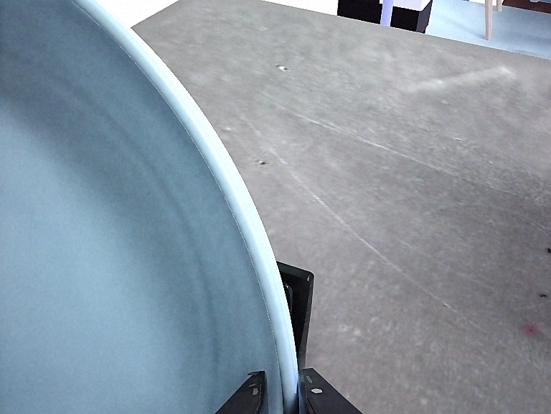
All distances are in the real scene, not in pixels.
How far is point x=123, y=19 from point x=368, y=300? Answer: 521 millimeters
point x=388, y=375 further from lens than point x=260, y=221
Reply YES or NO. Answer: YES
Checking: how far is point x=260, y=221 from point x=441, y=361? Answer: 305 millimeters
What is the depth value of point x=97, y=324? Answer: 162 millimeters
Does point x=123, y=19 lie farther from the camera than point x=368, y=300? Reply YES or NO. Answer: YES
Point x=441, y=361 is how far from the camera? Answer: 390 millimeters
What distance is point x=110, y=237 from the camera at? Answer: 153 millimeters
